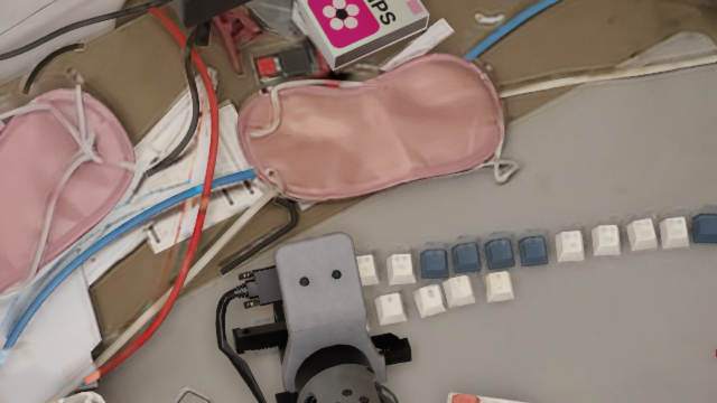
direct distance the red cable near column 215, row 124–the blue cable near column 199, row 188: 0.05 m
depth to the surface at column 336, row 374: 1.65 m
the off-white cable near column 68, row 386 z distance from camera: 1.77 m
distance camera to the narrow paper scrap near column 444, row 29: 1.87 m
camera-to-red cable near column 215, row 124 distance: 1.83 m
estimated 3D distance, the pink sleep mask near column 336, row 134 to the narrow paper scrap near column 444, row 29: 0.11 m
